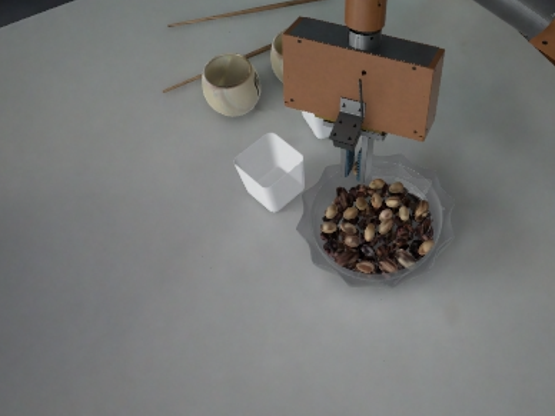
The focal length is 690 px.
Does the plastic cup seen at (272, 156) sit beyond the 39cm mark from the camera?
(A) No
(B) Yes
B
Estimate how far from the lens the clear bowl seen at (321, 199) is.
(A) 142.7cm
(B) 82.7cm
(C) 48.0cm
B
How far does the camera sit from the surface at (441, 270)?
(A) 24.0cm
(B) 143.6cm
(C) 43.6cm
(D) 79.2cm
D
Of the surface at (301, 373) and the cream ceramic cup seen at (238, 79), which has the smaller depth?
(A) the cream ceramic cup seen at (238, 79)
(B) the surface at (301, 373)
B
Estimate depth: the surface at (39, 373).
(A) 80.2cm
(B) 115.4cm
A
Give me the range from the camera to the surface at (394, 402).
(A) 689.3cm
(B) 71.9cm
(C) 152.8cm
(D) 324.5cm
B
The surface at (273, 72) or the surface at (293, 326), which one's closer?
(A) the surface at (293, 326)
(B) the surface at (273, 72)
A
